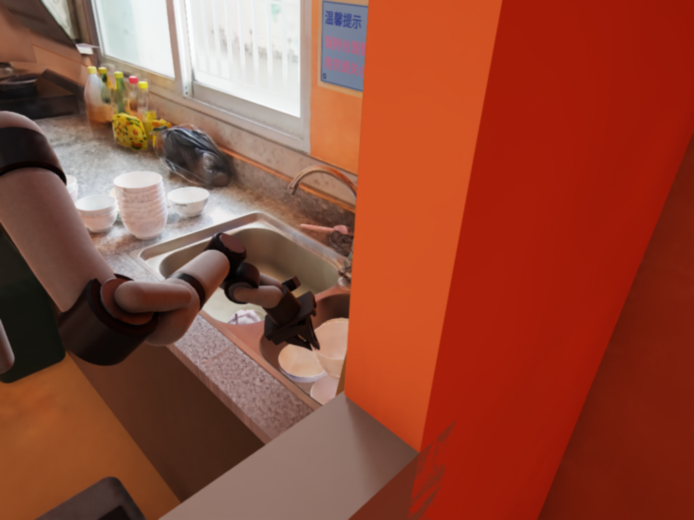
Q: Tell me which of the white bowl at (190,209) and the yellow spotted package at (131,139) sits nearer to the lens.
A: white bowl
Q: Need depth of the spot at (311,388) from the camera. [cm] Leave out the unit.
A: 105.9
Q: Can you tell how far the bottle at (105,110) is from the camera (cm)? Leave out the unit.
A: 200.8
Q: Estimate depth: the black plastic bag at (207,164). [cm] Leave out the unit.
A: 164.6
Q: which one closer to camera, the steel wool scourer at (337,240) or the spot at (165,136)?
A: steel wool scourer at (337,240)
